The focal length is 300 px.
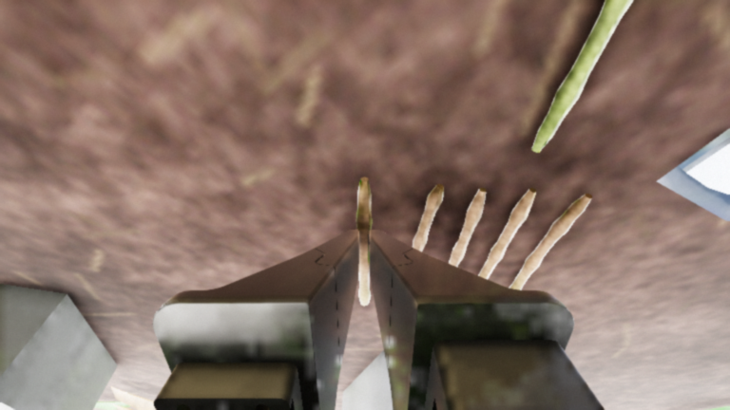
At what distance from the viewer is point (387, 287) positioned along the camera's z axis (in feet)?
0.267

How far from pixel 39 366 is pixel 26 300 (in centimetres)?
4.1

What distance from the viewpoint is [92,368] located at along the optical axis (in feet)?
0.798

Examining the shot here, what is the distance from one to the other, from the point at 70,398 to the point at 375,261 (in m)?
0.283

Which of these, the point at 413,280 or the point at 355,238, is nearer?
the point at 413,280

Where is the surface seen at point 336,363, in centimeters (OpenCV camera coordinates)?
(-0.8, 4.3, 8.3)

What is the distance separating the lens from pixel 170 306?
53mm

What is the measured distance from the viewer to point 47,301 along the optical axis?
18.6 centimetres

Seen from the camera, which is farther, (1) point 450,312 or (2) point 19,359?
(2) point 19,359

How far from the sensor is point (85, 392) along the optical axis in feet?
0.791

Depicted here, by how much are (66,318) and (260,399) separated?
23.2 centimetres

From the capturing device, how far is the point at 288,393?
0.054m

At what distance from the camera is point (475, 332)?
2.19 inches

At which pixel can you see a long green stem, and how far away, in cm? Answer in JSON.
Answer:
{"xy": [615, 9], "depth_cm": 7.8}

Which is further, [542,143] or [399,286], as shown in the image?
[542,143]

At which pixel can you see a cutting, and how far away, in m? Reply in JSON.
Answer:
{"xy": [462, 241], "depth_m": 0.144}

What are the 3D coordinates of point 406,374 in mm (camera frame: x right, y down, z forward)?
(9, 36, 65)

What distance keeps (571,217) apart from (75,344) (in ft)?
1.048

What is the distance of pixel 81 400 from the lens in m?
0.239
